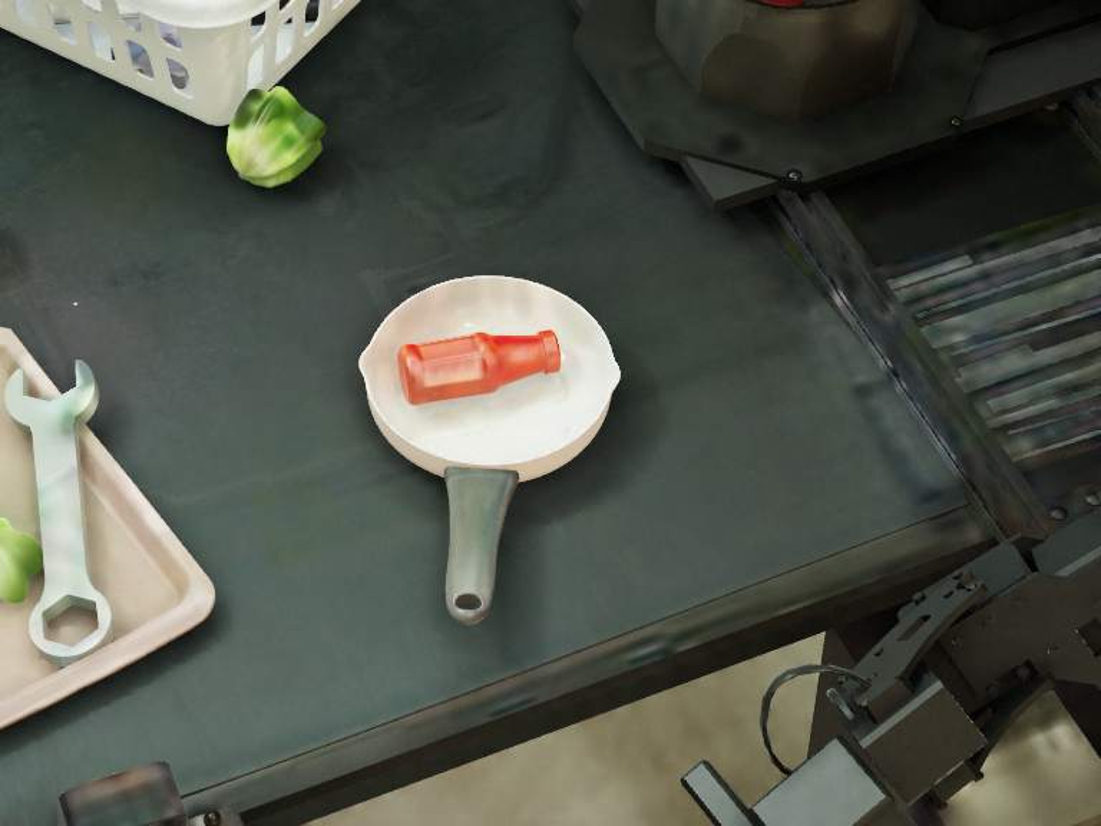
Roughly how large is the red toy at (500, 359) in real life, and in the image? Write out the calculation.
Physical size ≈ 7.7 cm
Opposite edges: (400, 376), (560, 350)
Size in the image = √((560 - 400)² + (376 - 350)²) = 162 px
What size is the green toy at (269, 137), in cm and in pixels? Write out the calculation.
Physical size ≈ 4.6 cm
Opposite edges: (239, 173), (299, 104)
Size in the image = √((299 - 239)² + (173 - 104)²) = 91 px
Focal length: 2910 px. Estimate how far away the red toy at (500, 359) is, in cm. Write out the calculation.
Depth = focal length × physical size / size in the image = 2910 × 7.7 / 162 = 138.3 cm
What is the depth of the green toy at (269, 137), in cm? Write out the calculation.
Depth = focal length × physical size / size in the image = 2910 × 4.6 / 91 = 147.1 cm
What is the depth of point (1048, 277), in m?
1.439
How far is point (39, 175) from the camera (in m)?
1.474
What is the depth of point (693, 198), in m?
1.470
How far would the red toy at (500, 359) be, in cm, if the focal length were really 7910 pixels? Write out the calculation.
Depth = focal length × physical size / size in the image = 7910 × 7.7 / 162 = 376.0 cm
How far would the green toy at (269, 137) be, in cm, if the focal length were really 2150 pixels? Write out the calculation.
Depth = focal length × physical size / size in the image = 2150 × 4.6 / 91 = 108.7 cm
